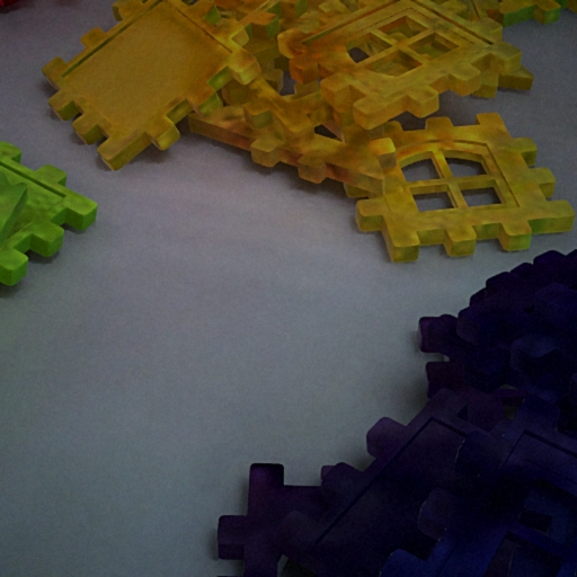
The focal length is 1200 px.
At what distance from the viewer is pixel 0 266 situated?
0.909ft

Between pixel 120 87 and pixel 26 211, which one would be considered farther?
pixel 120 87

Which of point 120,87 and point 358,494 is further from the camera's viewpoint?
point 120,87

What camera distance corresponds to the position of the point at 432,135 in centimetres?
32.7

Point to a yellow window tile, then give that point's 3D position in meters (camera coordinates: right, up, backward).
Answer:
[406, 221], at (0.029, 0.017, -0.299)

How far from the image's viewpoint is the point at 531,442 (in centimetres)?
21.5

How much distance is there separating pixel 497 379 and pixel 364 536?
4.0cm

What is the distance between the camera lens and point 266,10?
34.9 centimetres

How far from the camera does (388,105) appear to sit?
308 mm

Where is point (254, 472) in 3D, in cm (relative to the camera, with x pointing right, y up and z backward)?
(-0.7, -3.7, -23.8)

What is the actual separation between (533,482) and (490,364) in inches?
1.15

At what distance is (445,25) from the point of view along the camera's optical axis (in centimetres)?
33.5

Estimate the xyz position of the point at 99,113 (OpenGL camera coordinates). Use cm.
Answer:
(-5.2, 4.8, -33.0)

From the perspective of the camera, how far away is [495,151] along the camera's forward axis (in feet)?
1.058

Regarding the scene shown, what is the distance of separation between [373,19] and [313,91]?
0.093ft

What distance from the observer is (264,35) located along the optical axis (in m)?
0.345

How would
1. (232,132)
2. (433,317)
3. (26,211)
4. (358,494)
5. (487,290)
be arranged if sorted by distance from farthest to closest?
(232,132) > (26,211) > (433,317) > (487,290) > (358,494)
